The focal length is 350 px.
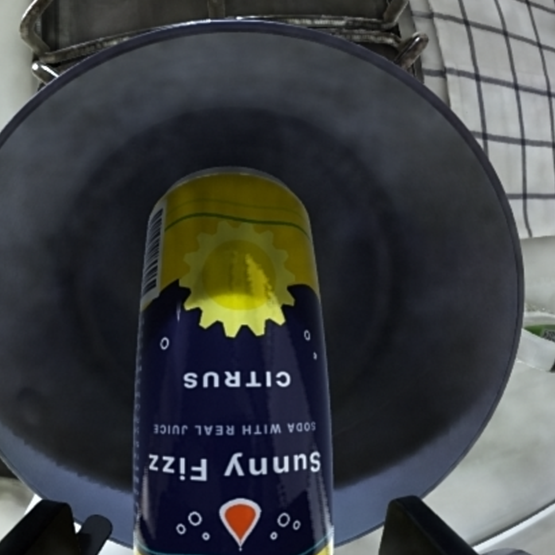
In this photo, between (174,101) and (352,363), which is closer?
(174,101)

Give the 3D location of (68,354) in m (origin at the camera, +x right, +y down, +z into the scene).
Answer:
(-0.092, 0.035, 0.133)

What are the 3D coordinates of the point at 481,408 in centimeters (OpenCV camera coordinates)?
(6.8, 4.2, 9.7)

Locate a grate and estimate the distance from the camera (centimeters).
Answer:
(392, 3), 14.6 centimeters

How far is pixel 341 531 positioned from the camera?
0.350ft

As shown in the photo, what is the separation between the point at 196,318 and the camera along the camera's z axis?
0.262ft

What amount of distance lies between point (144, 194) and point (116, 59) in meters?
0.085

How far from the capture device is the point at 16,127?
5.5 centimetres

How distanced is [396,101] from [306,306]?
5.7 centimetres

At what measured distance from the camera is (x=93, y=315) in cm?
14.7

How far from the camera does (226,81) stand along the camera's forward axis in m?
0.090

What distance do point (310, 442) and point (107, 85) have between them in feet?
0.316

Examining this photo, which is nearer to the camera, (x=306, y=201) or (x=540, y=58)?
(x=306, y=201)

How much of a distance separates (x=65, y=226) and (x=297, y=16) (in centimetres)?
16.2

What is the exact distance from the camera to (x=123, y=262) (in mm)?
143

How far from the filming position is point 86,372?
0.143 meters

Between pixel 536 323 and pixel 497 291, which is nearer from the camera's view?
pixel 497 291

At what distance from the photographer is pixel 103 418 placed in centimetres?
13.5
